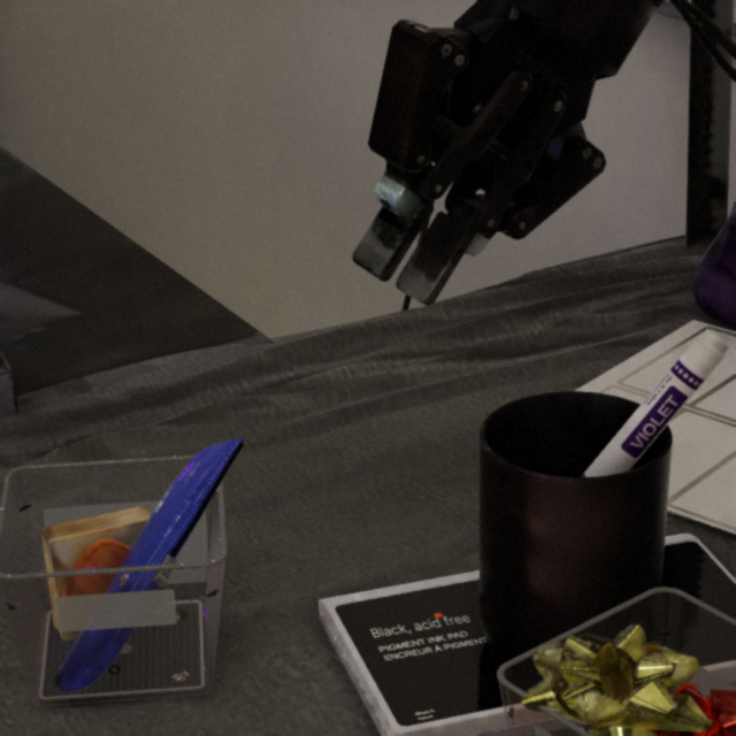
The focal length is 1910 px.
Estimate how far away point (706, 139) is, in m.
1.269
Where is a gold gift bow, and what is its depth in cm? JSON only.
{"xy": [603, 682], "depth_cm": 72.9}
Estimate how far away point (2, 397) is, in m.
1.079
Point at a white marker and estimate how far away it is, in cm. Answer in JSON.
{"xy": [643, 434], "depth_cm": 81.3}
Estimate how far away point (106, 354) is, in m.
1.187
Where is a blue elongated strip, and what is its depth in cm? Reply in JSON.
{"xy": [153, 539], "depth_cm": 86.5}
